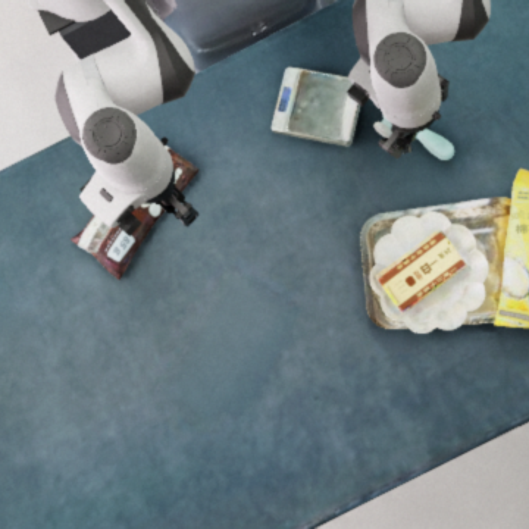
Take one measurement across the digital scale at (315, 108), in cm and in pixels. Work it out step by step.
Physical size ~ 12.9 cm
Edges: (277, 98), (358, 113)
Size in the image = sqrt((358 - 277)**2 + (113 - 98)**2) = 82 px
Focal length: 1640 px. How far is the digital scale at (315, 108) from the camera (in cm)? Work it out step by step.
Distance from the camera = focal length * physical size / size in the image = 1640 * 12.9 / 82 = 258.0 cm
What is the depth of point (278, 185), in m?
2.511
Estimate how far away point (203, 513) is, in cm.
242.3
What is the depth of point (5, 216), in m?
2.556
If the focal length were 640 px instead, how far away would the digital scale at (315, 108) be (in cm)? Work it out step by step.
Distance from the camera = focal length * physical size / size in the image = 640 * 12.9 / 82 = 100.7 cm
